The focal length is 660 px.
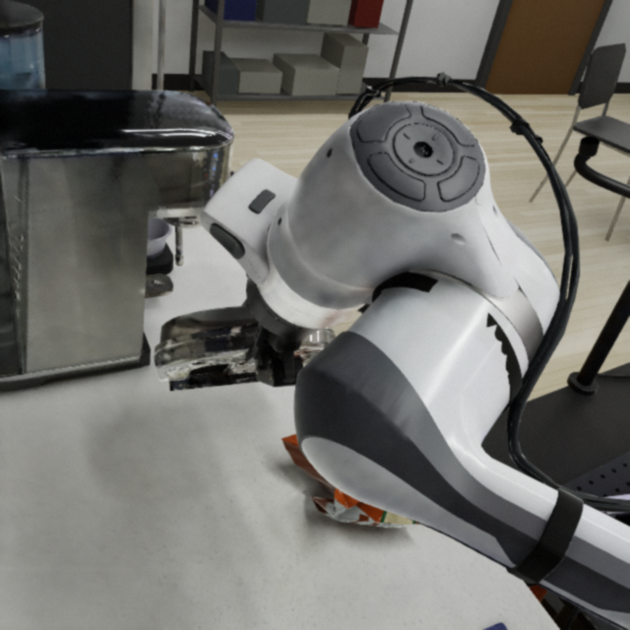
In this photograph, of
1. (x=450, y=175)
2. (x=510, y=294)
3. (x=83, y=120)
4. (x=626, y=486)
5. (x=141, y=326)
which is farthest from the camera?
(x=626, y=486)

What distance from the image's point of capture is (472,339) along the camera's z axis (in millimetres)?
339

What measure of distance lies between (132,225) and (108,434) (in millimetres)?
236

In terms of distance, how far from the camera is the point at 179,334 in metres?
0.62

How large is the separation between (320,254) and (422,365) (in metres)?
0.09

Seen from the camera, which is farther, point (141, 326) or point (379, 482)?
point (141, 326)

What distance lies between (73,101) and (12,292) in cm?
21.6

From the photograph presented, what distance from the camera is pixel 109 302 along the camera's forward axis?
0.75 meters

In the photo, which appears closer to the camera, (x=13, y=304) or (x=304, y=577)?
(x=304, y=577)

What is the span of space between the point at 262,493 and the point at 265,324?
27.6 centimetres

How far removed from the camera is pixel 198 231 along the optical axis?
1.13 m

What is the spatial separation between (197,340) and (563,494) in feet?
1.23

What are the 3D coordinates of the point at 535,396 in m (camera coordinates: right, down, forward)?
(0.763, 0.281, 2.274)

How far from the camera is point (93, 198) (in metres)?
0.67

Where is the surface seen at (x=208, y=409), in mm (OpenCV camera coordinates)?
(-130, 114, 800)

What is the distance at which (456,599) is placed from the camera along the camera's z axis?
2.131 ft

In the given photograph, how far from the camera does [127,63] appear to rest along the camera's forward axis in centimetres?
129.7

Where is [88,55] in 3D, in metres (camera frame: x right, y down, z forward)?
(-0.433, -0.495, 1.256)

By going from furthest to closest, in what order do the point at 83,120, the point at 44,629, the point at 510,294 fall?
the point at 83,120
the point at 44,629
the point at 510,294

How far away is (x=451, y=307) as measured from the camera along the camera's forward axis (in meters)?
0.34

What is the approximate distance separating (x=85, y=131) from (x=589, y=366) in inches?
32.33

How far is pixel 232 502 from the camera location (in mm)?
697

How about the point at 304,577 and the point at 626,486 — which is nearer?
the point at 304,577
